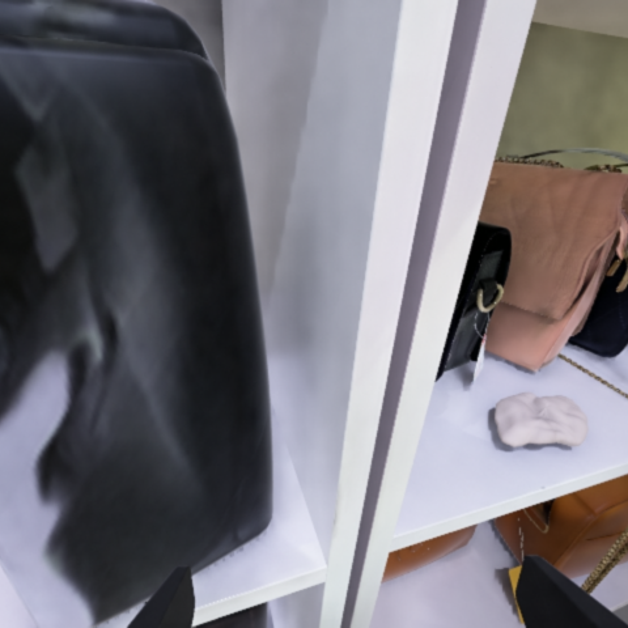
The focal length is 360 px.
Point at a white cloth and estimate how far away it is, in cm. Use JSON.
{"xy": [538, 412], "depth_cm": 26.8}
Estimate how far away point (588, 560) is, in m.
0.445
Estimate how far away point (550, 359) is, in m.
0.343
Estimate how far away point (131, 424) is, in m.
0.114
